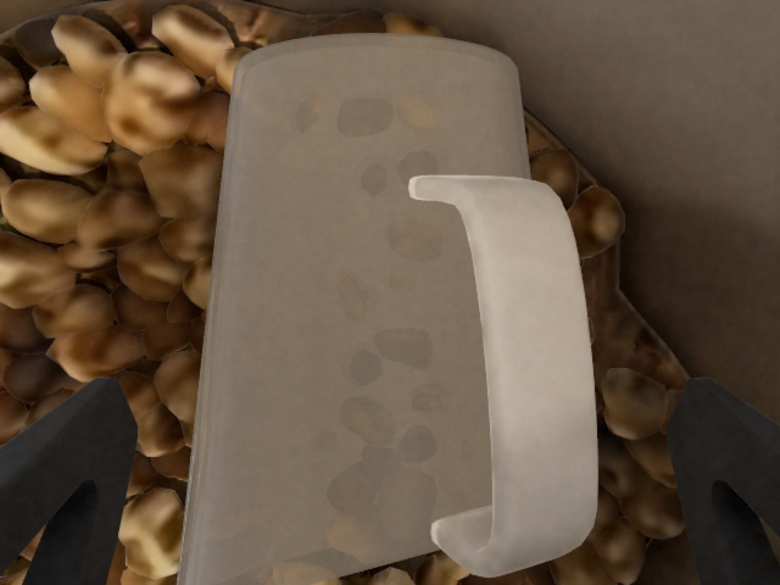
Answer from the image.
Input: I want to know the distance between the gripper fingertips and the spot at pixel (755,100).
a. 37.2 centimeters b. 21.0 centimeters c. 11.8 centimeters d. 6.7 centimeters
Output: d.
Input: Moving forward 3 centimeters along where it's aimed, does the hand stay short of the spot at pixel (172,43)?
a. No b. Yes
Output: b.
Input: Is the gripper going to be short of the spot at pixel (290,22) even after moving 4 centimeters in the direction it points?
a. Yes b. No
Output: a.
